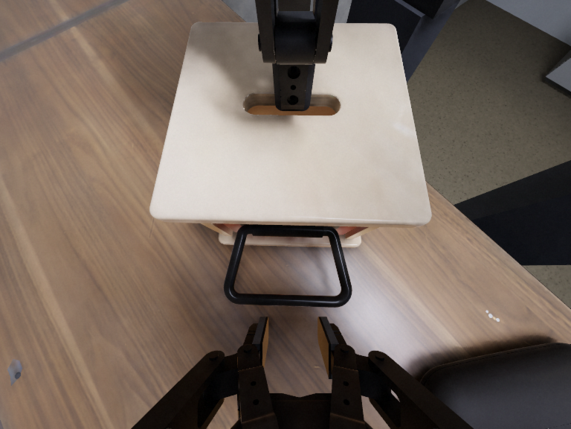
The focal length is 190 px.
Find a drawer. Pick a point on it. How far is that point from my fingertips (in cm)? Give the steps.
Where the fingertips would meet: pixel (293, 331), depth ≈ 15.3 cm
Drawer: pixel (335, 302), depth ≈ 14.7 cm
Ahead = object depth - fingertip depth = 14.7 - 15.3 = -0.6 cm
Right of the fingertips ≈ 3.2 cm
Down from the fingertips ≈ -2.6 cm
Total distance = sqrt(ahead^2 + right^2 + down^2) = sqrt((-0.6)^2 + 3.2^2 + (-2.6)^2) = 4.2 cm
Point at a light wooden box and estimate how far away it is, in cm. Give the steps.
Pixel: (222, 146)
Edge pixels: (166, 134), (416, 135)
Size in the image = sqrt((416 - 166)^2 + (135 - 134)^2) = 250 px
Real size ≈ 14.7 cm
Distance = focal length * real size / size in the image = 190 * 14.7 / 250 = 11.2 cm
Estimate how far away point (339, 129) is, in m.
0.112
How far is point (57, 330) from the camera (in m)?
0.184
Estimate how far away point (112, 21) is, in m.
0.304
